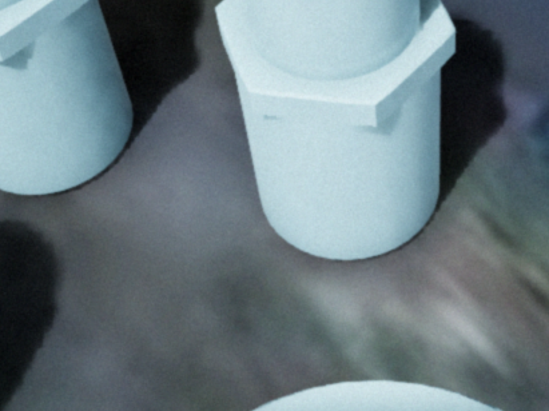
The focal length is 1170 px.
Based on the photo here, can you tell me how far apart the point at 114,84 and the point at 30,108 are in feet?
0.061

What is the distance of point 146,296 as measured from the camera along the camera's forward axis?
0.196 meters

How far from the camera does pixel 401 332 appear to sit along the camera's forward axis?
0.611 ft

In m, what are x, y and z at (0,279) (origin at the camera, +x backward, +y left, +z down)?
(-0.201, 0.046, 0.013)

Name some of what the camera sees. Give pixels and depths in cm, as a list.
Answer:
- pipe adapter (331, 111): 16.3 cm

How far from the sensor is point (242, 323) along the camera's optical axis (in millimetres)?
191

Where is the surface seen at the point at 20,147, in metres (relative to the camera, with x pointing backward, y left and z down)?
(-0.199, 0.042, -0.010)

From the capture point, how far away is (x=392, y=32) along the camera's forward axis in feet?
0.526

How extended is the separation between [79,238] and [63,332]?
19mm

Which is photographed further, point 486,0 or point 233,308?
point 486,0

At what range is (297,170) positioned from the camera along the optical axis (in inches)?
6.99

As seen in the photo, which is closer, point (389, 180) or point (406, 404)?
point (406, 404)

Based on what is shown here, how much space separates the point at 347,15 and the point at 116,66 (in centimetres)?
6.5

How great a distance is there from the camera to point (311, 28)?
0.510 feet

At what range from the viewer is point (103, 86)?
0.659ft

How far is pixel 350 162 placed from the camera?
0.173 metres

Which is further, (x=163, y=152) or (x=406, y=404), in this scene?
(x=163, y=152)

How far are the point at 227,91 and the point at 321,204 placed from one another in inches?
1.83
